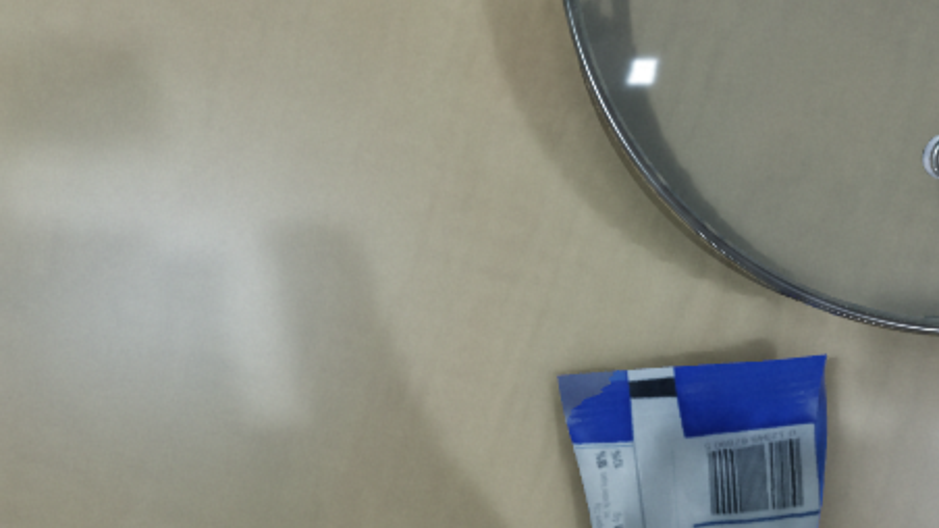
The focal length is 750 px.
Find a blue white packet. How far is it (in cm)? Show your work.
Position in the image: (678, 437)
Edges: (588, 505), (822, 504)
Size in the image = √((822 − 588)² + (505 − 504)²) = 234 px
True size ≈ 6.2 cm
Depth = focal length × true size ÷ size in the image = 750 × 6.2 ÷ 234 = 19.9 cm
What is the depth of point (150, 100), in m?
0.221
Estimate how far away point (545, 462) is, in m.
0.220
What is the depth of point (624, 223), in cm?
21.9
